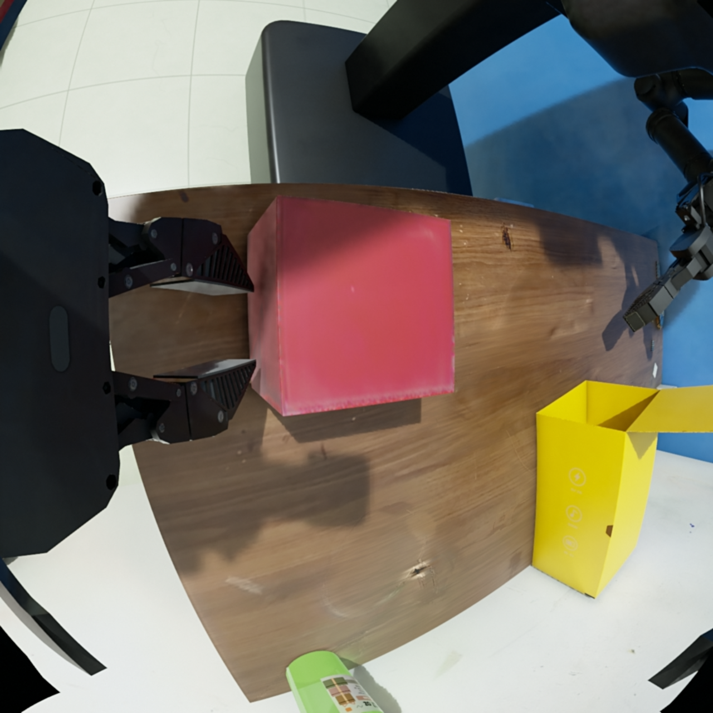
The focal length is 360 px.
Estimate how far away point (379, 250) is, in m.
0.19
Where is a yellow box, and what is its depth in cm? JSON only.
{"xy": [613, 458], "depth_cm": 30.8}
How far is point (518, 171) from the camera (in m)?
0.95
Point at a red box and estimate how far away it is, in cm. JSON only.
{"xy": [323, 320], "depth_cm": 17.9}
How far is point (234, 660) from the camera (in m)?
0.25
